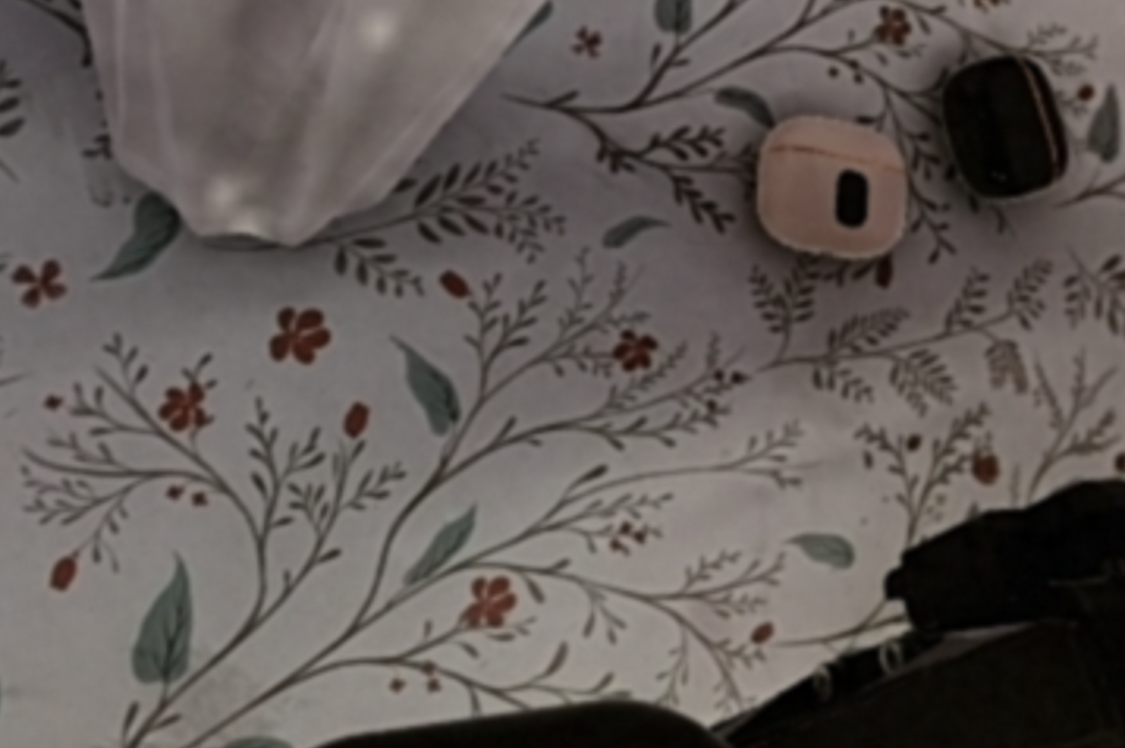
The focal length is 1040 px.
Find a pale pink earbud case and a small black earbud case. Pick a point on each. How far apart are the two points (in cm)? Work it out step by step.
Pale pink earbud case: pixel (812, 161), depth ≈ 34.1 cm
Small black earbud case: pixel (1026, 130), depth ≈ 37.4 cm
Difference across the image ≈ 8.6 cm
Depth difference = 37.4 − 34.1 = 3.3 cm
Straight-line distance = √(difference across the image² + depth difference²) = √(8.6² + 3.3²) = 9.2 cm
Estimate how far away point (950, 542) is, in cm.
18.2
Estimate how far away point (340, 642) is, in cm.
28.9
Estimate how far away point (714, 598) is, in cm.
33.1
